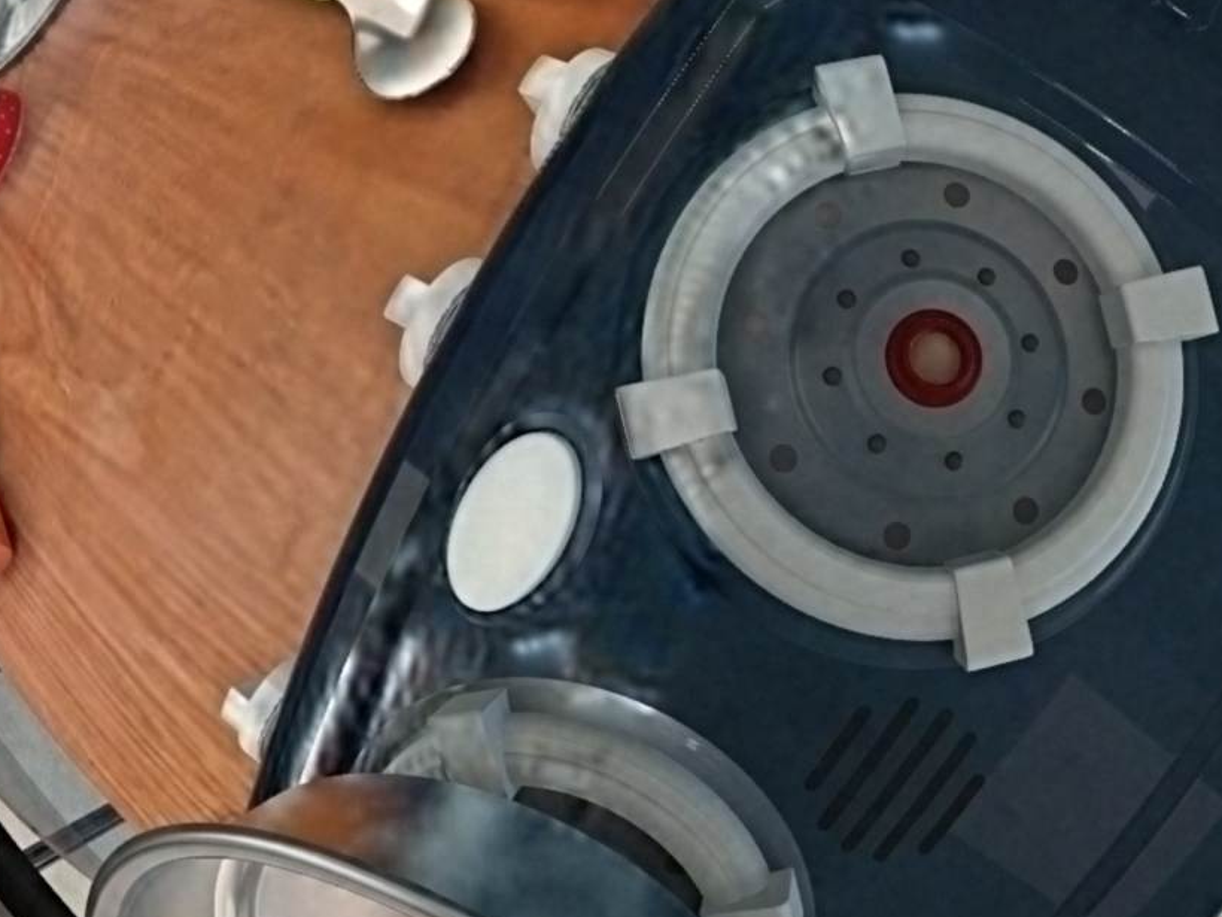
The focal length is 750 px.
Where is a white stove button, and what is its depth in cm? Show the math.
Position in the image: (494, 567)
Edges: (470, 608), (557, 434)
Apparent size = √((557 − 470)² + (608 − 434)²) = 195 px
True size ≈ 3.0 cm
Distance = focal length × true size / apparent size = 750 × 3.0 / 195 = 11.5 cm
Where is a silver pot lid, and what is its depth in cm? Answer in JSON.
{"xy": [42, 20], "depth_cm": 14.9}
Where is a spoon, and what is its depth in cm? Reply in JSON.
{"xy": [441, 36], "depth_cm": 13.8}
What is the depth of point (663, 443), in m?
0.097
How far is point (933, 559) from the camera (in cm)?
10.3
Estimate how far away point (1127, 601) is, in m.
0.102
